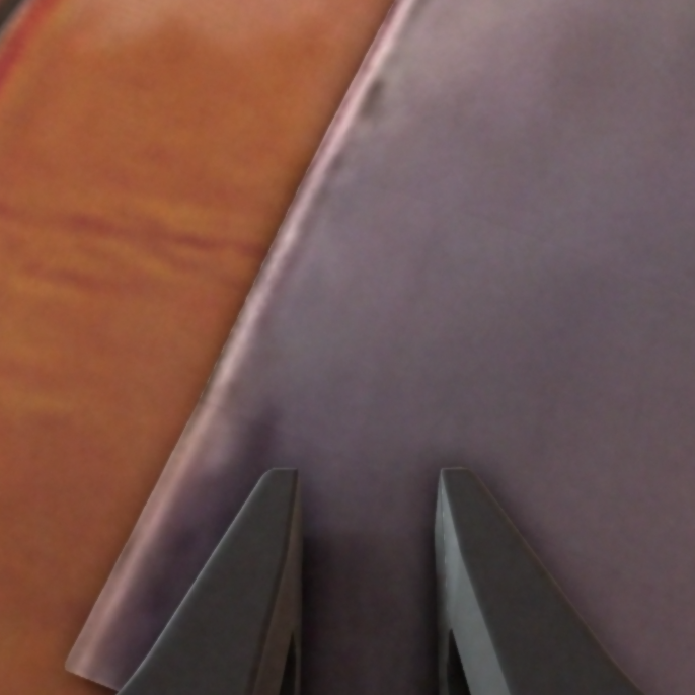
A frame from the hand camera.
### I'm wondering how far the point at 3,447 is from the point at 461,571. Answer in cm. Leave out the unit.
5.8

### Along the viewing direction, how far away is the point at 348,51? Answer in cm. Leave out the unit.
12.0

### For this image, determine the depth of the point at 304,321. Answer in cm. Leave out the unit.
10.3

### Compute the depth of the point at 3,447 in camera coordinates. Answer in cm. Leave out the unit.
10.4

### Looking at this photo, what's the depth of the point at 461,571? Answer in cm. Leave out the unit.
7.1

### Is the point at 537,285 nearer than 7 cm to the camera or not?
no

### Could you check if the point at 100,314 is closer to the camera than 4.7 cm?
no

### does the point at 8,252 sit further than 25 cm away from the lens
no

